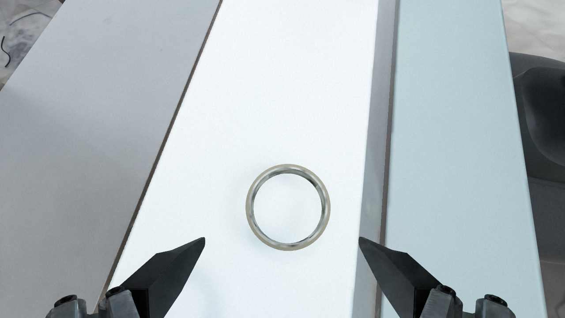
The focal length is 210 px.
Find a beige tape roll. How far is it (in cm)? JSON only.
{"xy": [324, 206], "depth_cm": 21.0}
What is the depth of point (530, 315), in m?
0.196
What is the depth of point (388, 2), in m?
0.397
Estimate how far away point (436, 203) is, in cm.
22.8
